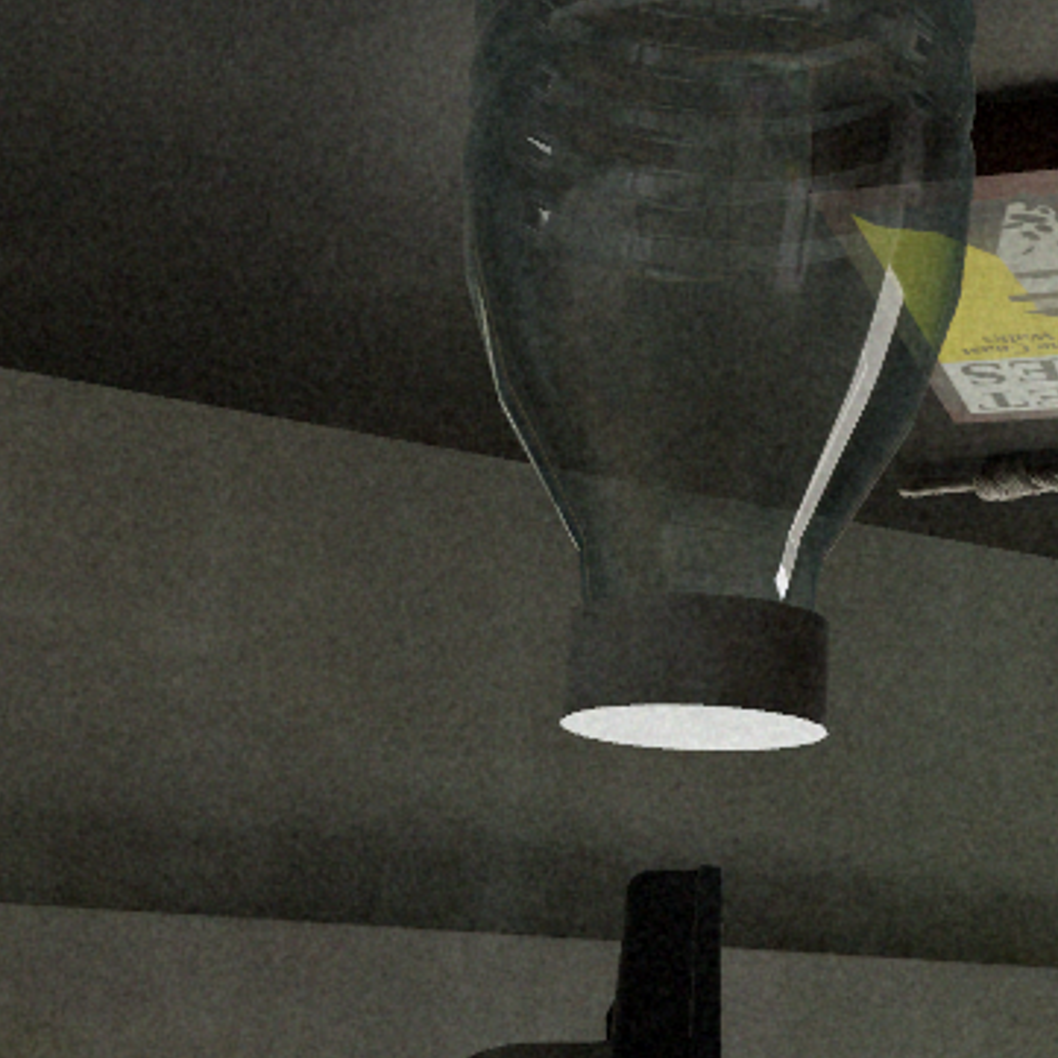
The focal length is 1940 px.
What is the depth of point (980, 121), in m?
0.49
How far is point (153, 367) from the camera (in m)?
0.71
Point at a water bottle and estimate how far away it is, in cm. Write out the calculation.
Pixel: (690, 77)
Edges: (463, 237), (966, 237)
Span in pixels = 966 - 463 = 503 px
Physical span ~ 5.6 cm
Depth = focal length * physical span / span in pixels = 1940 * 5.6 / 503 = 21.6 cm
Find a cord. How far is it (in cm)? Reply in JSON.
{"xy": [1015, 482], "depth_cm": 76.3}
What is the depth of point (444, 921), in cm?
114.8
